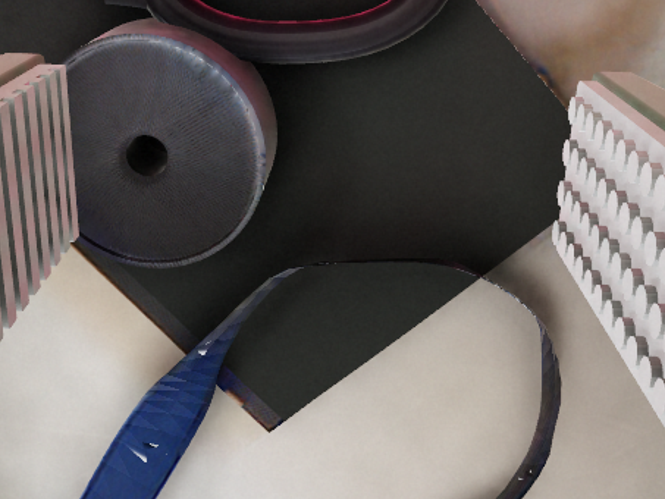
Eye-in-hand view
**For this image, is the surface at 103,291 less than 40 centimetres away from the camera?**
Yes.

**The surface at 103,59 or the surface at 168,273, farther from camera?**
As for the surface at 103,59 and the surface at 168,273, the farther away is the surface at 168,273.

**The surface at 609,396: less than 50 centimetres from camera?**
Yes.

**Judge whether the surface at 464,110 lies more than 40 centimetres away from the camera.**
No.

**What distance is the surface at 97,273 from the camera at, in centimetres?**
In this image, the depth of the surface at 97,273 is roughly 23.6 centimetres.

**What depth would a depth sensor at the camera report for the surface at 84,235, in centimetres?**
From where the picture was taken, the surface at 84,235 is about 20.5 centimetres away.

